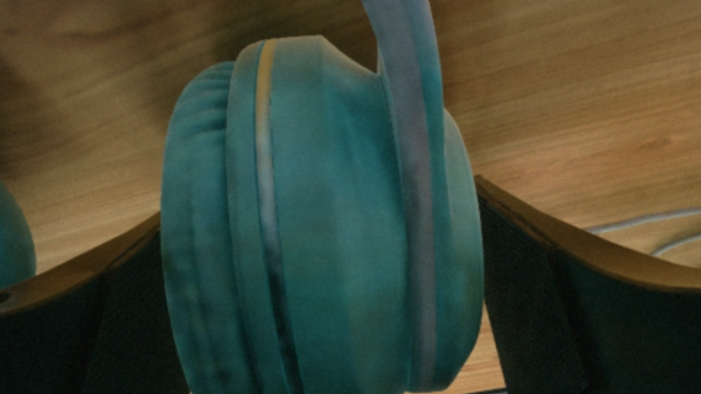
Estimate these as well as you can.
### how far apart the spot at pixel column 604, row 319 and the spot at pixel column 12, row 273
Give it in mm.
133 mm.

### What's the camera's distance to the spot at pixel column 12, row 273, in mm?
127 mm.

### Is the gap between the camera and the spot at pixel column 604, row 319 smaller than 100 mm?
Yep.

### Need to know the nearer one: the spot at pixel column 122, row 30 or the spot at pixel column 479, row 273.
The spot at pixel column 479, row 273.

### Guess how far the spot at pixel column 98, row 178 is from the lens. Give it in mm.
155 mm.

